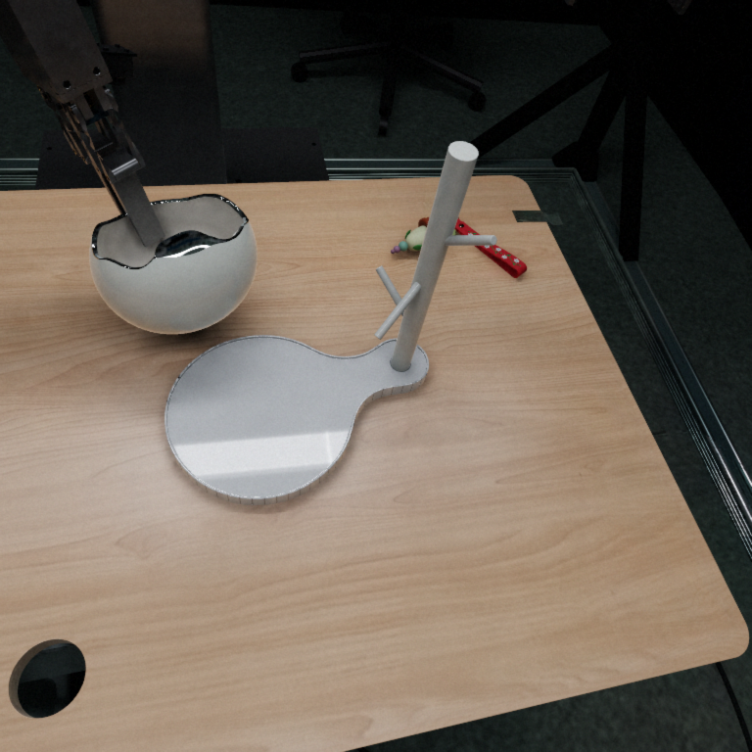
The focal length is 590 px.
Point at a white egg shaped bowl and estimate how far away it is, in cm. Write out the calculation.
Location: (210, 270)
Edge pixels: (93, 278), (257, 254)
Size in the image = √((257 − 93)² + (278 − 254)²) = 166 px
Real size ≈ 13.2 cm
Depth = focal length × real size ÷ size in the image = 590 × 13.2 ÷ 166 = 46.9 cm
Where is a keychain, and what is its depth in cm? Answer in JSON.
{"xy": [496, 253], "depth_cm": 69.0}
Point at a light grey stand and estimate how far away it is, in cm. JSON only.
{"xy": [288, 437], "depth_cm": 52.5}
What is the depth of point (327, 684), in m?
0.434
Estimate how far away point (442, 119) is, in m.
1.926
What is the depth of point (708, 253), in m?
1.718
